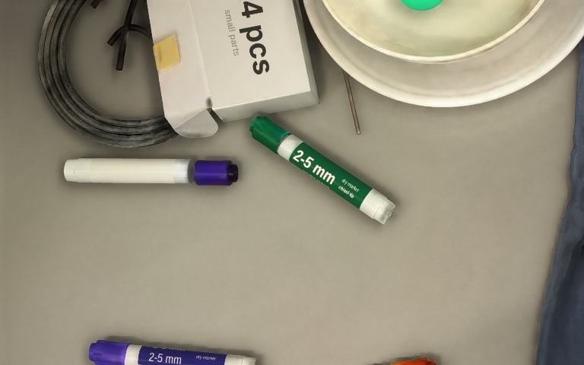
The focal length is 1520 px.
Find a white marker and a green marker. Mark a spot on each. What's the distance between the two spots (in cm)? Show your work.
White marker: pixel (99, 170), depth ≈ 112.7 cm
Green marker: pixel (371, 196), depth ≈ 107.7 cm
Offset across the image ≈ 19.9 cm
Depth offset = 112.7 - 107.7 = 5.0 cm
Distance = sqrt(offset across the image^2 + depth offset^2) = sqrt(19.9^2 + 5.0^2) = 20.5 cm
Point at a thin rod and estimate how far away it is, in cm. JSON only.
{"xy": [355, 120], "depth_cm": 111.0}
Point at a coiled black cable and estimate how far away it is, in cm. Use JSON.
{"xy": [51, 61], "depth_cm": 116.8}
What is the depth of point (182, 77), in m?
1.120
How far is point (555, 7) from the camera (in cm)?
109.6
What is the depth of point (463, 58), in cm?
103.1
